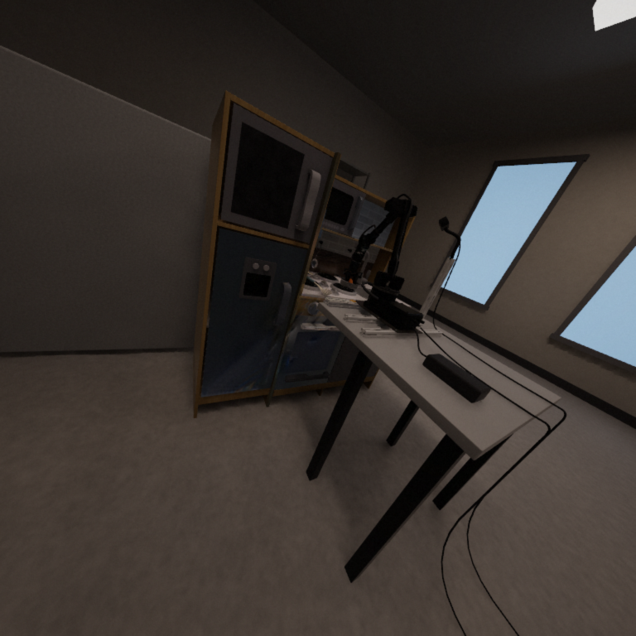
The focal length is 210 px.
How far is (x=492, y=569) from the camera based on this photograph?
28.26 inches

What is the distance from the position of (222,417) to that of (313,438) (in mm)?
410

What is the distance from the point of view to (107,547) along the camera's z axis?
525 millimetres

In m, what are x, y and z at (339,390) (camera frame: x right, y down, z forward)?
(0.134, 0.444, 1.306)

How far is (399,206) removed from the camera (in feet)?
2.384

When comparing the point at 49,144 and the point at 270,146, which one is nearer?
the point at 270,146

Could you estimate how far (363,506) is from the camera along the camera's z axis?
2.536 feet

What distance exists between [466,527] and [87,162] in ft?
6.221

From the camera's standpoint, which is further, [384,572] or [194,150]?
[194,150]

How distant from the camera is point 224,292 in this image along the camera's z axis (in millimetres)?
694

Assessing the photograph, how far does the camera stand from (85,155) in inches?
28.21

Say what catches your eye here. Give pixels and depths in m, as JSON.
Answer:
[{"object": "freezer door", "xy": [264, 183], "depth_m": 0.599}, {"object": "fridge door", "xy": [235, 346], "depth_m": 0.808}, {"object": "oven door", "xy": [307, 366], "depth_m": 1.047}]

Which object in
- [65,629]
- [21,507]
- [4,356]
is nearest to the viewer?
[65,629]

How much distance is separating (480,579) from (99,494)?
3.866ft

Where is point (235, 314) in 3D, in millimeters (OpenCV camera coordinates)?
(-288, -13, 746)

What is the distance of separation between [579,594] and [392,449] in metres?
0.686

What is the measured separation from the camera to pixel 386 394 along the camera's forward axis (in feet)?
4.612

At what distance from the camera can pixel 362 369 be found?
1.959 ft
